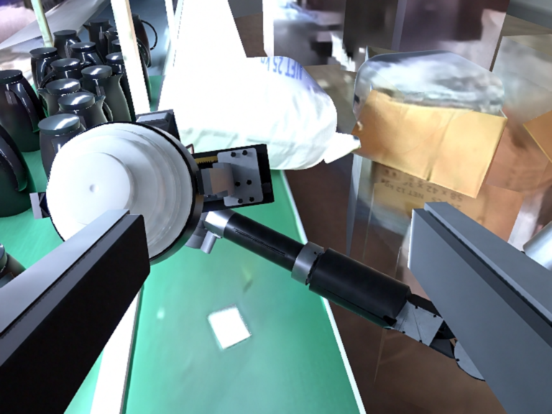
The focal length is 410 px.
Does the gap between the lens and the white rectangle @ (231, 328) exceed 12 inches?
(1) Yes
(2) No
1

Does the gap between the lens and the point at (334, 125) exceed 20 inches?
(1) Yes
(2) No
1

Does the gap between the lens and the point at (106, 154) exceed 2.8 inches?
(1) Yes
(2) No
1

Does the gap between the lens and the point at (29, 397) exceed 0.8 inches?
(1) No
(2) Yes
2

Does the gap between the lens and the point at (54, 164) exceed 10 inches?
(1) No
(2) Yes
1

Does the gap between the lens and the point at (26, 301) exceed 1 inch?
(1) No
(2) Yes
2

